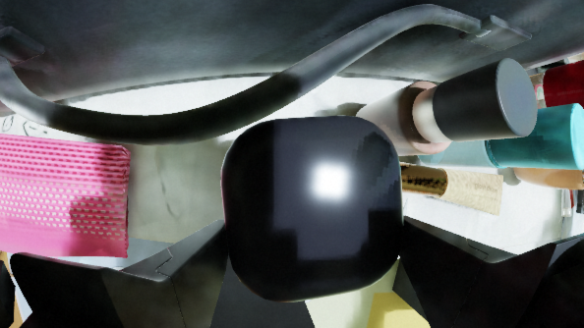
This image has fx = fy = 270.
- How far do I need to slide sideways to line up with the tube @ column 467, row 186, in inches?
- 5.0in right
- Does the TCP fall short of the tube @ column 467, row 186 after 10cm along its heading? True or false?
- false
